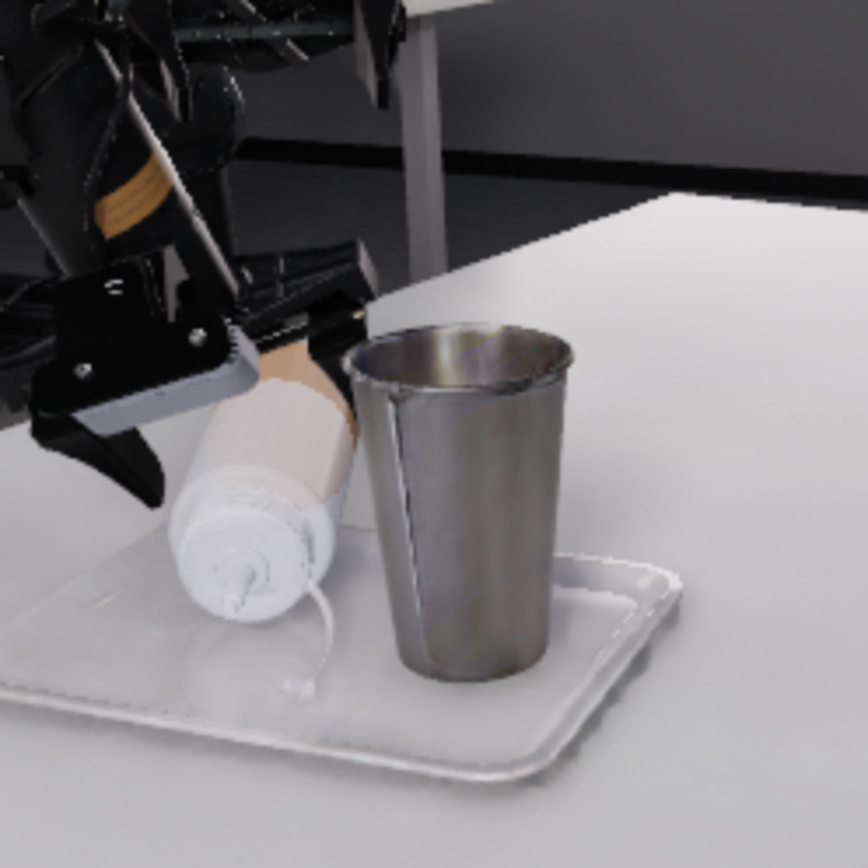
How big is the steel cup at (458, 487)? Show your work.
Actual size ≈ 14.2 cm
Endpoints: (458, 326), (458, 682)
Size in the image = 682 - 326 = 356 px
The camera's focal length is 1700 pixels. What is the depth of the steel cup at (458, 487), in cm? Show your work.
Distance = focal length * actual size / size in the image = 1700 * 14.2 / 356 = 67.8 cm
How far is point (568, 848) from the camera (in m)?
0.556
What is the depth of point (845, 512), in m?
0.833
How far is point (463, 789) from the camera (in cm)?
59.2
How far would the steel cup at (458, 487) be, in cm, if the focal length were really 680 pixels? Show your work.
Distance = focal length * actual size / size in the image = 680 * 14.2 / 356 = 27.1 cm
